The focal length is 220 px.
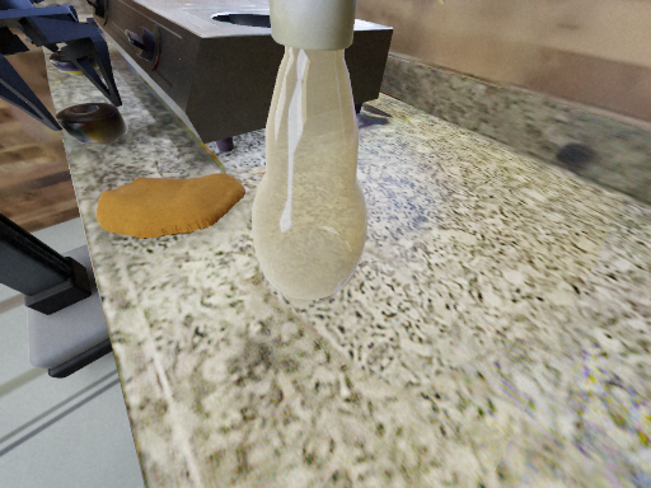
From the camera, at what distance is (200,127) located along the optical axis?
27.7 cm

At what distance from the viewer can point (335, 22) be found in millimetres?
80

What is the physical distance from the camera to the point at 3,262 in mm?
626

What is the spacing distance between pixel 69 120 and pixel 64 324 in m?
0.842

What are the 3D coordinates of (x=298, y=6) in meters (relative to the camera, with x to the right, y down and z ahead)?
(-0.009, -0.081, 0.076)

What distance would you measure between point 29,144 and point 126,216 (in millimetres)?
1483

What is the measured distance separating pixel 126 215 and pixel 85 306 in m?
0.916

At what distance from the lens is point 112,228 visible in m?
0.217

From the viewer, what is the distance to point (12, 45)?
0.839 feet

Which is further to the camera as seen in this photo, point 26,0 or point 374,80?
point 374,80

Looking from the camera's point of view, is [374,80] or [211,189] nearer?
[211,189]

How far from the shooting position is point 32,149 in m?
1.038

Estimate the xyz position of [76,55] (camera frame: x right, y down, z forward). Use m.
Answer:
(-0.338, -0.257, 0.303)

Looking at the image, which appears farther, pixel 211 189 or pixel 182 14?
pixel 182 14

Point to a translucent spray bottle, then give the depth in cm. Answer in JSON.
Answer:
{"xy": [305, 173], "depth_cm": 11.5}

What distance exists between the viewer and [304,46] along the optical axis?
0.084 metres

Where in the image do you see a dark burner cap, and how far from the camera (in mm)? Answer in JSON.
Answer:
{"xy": [95, 121], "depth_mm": 296}

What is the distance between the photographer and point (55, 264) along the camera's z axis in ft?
2.363

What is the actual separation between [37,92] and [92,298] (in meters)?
0.936
